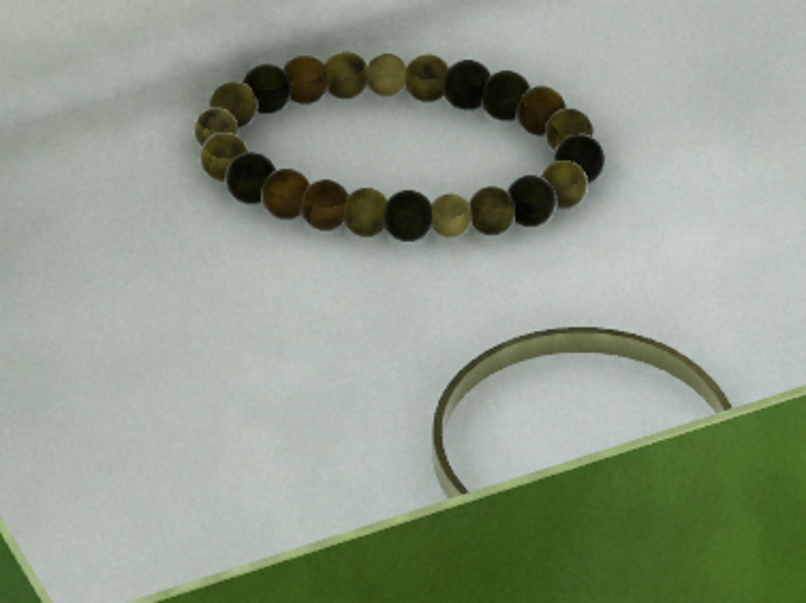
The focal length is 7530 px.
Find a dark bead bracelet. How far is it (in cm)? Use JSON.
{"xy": [415, 214], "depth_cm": 150.4}
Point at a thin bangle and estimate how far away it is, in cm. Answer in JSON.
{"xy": [674, 366], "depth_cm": 147.8}
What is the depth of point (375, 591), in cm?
135.5
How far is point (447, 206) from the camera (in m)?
1.505
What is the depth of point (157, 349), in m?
1.482
